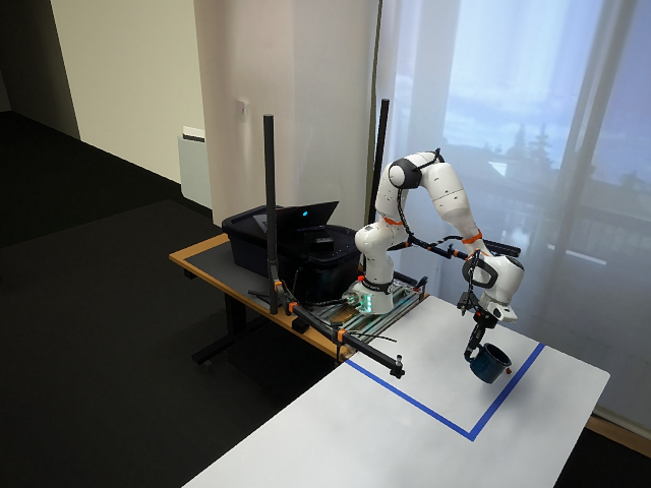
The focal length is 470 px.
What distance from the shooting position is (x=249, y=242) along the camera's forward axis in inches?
84.69

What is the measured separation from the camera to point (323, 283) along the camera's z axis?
2.035 metres

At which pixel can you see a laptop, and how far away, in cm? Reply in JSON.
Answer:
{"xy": [285, 215], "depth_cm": 207.6}

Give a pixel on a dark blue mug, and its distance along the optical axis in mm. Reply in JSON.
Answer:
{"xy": [495, 363], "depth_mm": 1495}

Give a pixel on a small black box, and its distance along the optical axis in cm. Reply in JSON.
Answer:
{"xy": [320, 240], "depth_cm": 207.3}

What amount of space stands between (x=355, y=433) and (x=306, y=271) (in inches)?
30.43

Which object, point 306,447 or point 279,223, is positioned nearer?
point 306,447

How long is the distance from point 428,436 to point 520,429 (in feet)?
0.985

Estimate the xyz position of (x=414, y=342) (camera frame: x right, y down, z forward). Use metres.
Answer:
(0.354, 0.391, 1.864)

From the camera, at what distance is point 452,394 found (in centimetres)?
161.6

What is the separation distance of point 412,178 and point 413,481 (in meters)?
0.906

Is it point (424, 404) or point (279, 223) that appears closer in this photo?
point (424, 404)

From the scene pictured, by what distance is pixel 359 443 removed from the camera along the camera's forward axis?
1.428 metres

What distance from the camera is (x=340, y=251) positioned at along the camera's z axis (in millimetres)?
2039

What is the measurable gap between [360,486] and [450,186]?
0.924 meters

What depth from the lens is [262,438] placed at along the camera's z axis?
143.7 centimetres

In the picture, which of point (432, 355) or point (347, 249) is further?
point (347, 249)

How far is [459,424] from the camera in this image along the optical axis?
4.930 feet

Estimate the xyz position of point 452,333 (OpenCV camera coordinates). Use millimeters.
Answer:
(518, 368, 1916)

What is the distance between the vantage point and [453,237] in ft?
5.035
